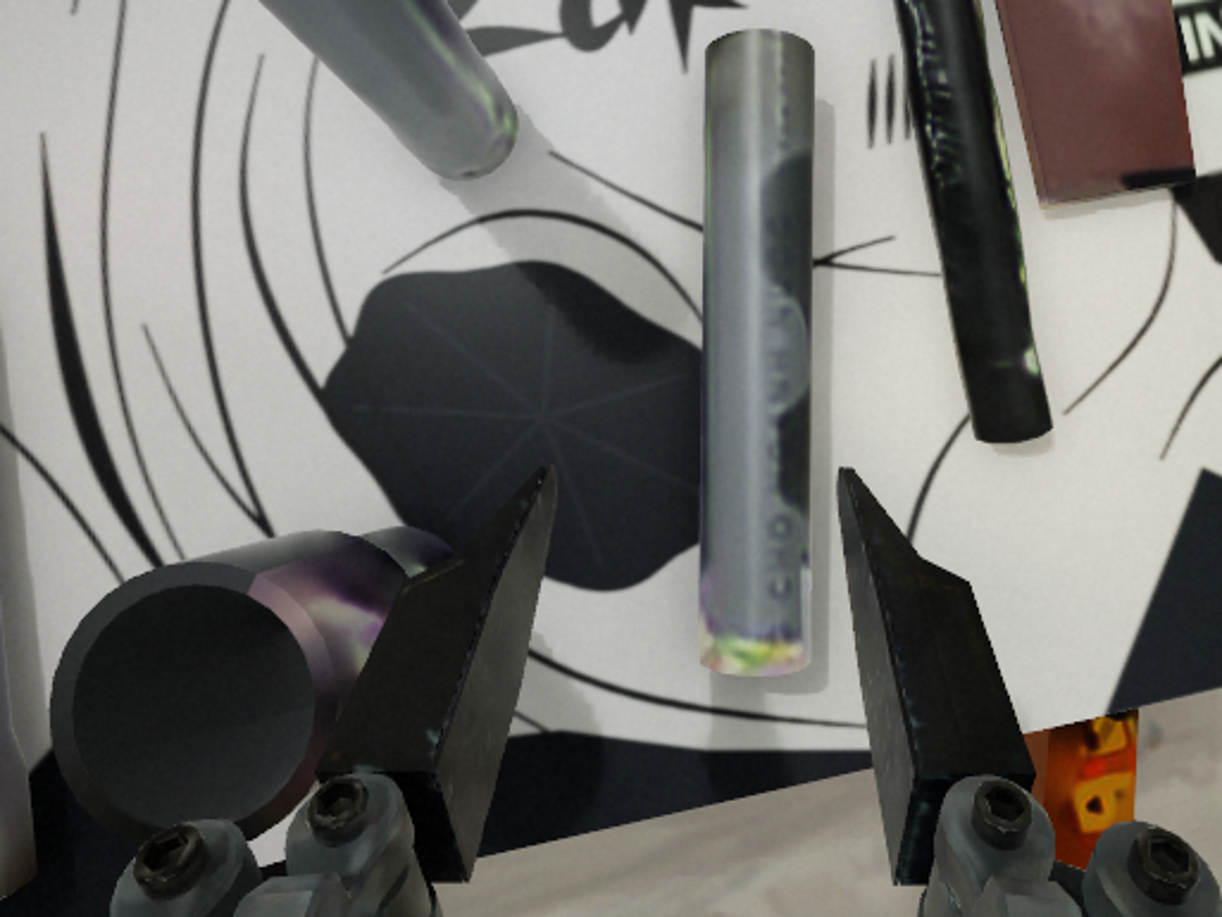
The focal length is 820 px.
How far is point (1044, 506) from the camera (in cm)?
20.2
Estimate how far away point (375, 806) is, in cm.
7.5
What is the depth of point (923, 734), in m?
0.083
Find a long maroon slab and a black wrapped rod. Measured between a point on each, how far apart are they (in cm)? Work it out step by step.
Long maroon slab: pixel (1094, 129), depth ≈ 20.1 cm
Black wrapped rod: pixel (925, 27), depth ≈ 20.1 cm
Difference in the image plane ≈ 4.9 cm
Depth difference = 20.1 - 20.1 = 0.0 cm
Distance = sqrt(difference in the image plane^2 + depth difference^2) = sqrt(4.9^2 + 0.0^2) = 4.9 cm
